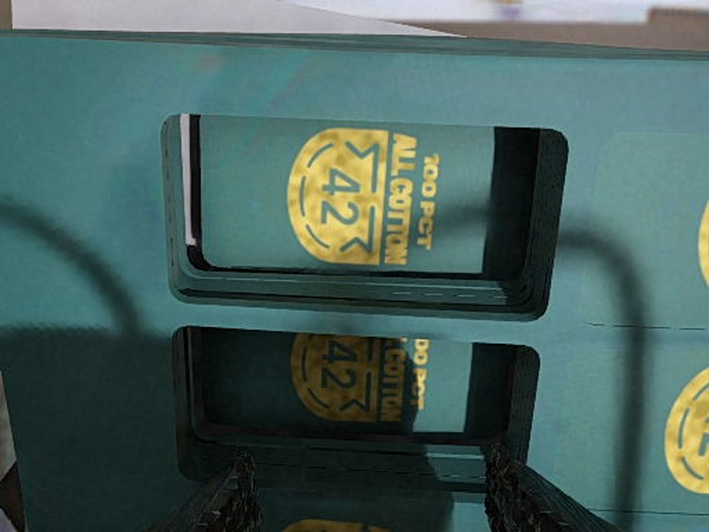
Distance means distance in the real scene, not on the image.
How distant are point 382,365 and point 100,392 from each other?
0.068m

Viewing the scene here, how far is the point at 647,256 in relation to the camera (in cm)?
13.7

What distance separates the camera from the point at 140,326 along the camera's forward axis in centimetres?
14.7

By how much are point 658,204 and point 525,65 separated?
3.8cm

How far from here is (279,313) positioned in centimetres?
14.4

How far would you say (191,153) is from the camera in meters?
0.180

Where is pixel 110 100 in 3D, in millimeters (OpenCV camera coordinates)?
(-48, -32, 132)

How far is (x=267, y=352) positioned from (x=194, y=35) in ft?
0.258

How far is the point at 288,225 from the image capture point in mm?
164

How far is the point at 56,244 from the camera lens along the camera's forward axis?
142 mm

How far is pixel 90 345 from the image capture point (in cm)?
14.9

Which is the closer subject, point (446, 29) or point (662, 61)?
point (662, 61)

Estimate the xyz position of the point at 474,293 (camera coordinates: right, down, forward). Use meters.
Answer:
(0.027, 0.006, 0.155)

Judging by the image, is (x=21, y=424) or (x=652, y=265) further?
(x=21, y=424)

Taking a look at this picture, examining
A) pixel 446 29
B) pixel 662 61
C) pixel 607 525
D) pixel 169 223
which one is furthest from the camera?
pixel 446 29

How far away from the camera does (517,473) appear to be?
0.118 m

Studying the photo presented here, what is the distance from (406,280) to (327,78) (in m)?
0.052
